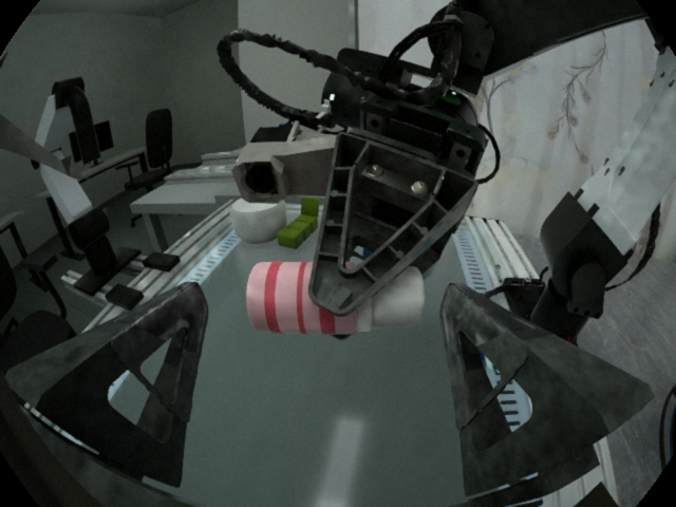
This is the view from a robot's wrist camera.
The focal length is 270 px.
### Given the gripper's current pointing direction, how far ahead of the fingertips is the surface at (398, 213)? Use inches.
2.7 inches more.

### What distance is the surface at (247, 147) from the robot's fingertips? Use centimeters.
It's 11.4 centimeters.

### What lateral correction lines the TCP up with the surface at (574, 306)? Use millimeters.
Around 211 millimeters to the right.

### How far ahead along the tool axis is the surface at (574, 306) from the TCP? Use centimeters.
3.9 centimeters along the approach axis.

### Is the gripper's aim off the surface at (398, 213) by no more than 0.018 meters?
nope

